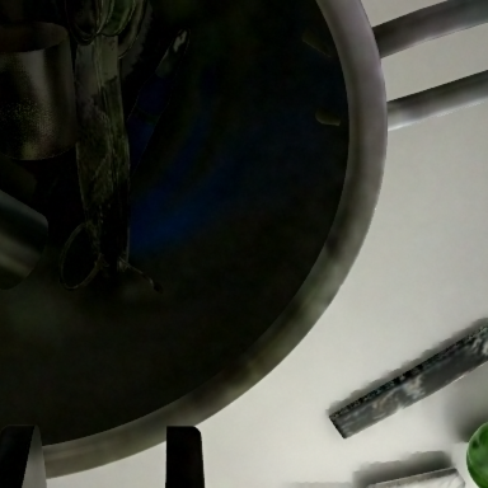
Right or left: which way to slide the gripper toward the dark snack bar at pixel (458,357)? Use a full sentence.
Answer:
Relative to my fingers, the dark snack bar is on my right.
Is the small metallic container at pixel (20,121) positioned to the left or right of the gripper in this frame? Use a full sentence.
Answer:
To bring the tool in line with the small metallic container, nudge it left.
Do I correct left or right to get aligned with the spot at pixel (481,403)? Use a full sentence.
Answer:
In this image, the spot at pixel (481,403) sits on the gripper's right.
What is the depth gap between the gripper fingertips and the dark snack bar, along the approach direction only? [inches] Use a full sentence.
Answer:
The approach-axis offset between the TCP and the dark snack bar is 9.3 inches.
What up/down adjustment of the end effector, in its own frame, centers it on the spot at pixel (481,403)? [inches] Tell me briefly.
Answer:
Move 7.9 inches down.
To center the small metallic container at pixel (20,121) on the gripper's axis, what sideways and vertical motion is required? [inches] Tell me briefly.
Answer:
Shift 1.3 inches to the left and 1.5 inches up.
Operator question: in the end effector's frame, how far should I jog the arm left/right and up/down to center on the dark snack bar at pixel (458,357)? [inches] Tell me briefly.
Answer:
It's 7.6 inches to the right and 5.7 inches down.
